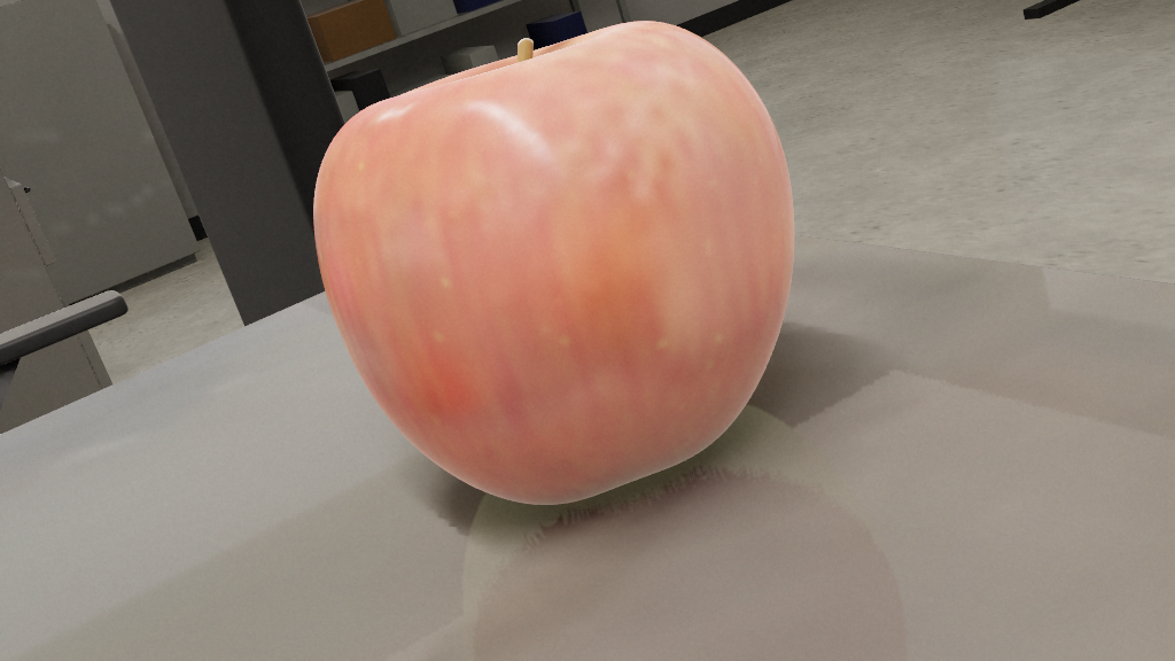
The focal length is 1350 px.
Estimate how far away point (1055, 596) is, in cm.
15.9
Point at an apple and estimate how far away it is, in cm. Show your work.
Position in the image: (614, 284)
Opposite edges: (348, 352), (789, 175)
Span in pixels = √((789 - 348)² + (352 - 175)²) = 475 px
Physical span ≈ 7.3 cm
Depth = focal length · physical span / span in pixels = 1350 · 7.3 / 475 = 20.7 cm
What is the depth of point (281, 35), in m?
0.909
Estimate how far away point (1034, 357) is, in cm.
22.0
